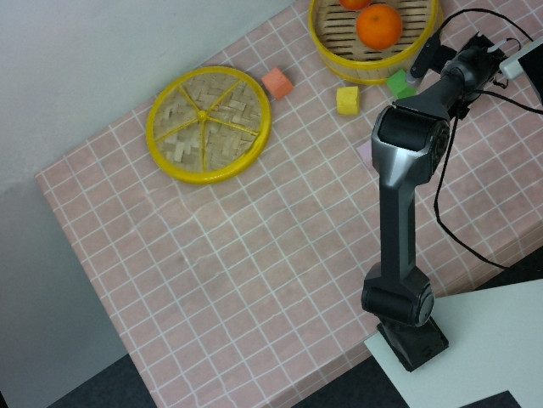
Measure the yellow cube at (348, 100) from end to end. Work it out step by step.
True span ≈ 4.7 cm
Endpoints: (348, 86), (348, 114)
Apparent span = 114 − 86 = 28 px
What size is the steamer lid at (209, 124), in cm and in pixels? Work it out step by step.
True span ≈ 21.9 cm
Endpoints: (151, 154), (266, 96)
Apparent span = √((266 − 151)² + (154 − 96)²) = 129 px
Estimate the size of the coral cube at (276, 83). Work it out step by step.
True span ≈ 5.0 cm
Endpoints: (268, 72), (286, 95)
Apparent span = √((286 − 268)² + (95 − 72)²) = 29 px
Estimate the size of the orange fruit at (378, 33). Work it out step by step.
True span ≈ 7.6 cm
Endpoints: (378, 4), (378, 50)
Apparent span = 50 − 4 = 46 px
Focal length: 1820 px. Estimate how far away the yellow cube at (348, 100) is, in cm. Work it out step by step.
Depth = focal length × true span ÷ apparent span = 1820 × 4.7 ÷ 28 = 305.5 cm
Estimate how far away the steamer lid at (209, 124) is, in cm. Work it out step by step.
Depth = focal length × true span ÷ apparent span = 1820 × 21.9 ÷ 129 = 309.0 cm
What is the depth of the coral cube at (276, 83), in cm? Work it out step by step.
Depth = focal length × true span ÷ apparent span = 1820 × 5.0 ÷ 29 = 313.8 cm
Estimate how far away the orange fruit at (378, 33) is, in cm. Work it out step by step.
Depth = focal length × true span ÷ apparent span = 1820 × 7.6 ÷ 46 = 300.7 cm
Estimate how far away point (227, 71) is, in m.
3.129
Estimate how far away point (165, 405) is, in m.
2.909
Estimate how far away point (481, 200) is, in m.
2.928
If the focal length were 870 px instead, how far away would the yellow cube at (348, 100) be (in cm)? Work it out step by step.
Depth = focal length × true span ÷ apparent span = 870 × 4.7 ÷ 28 = 146.0 cm
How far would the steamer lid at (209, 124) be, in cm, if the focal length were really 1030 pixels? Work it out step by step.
Depth = focal length × true span ÷ apparent span = 1030 × 21.9 ÷ 129 = 174.9 cm
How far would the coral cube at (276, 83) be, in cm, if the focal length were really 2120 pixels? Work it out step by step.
Depth = focal length × true span ÷ apparent span = 2120 × 5.0 ÷ 29 = 365.5 cm
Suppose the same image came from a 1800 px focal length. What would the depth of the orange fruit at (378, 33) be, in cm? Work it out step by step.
Depth = focal length × true span ÷ apparent span = 1800 × 7.6 ÷ 46 = 297.4 cm
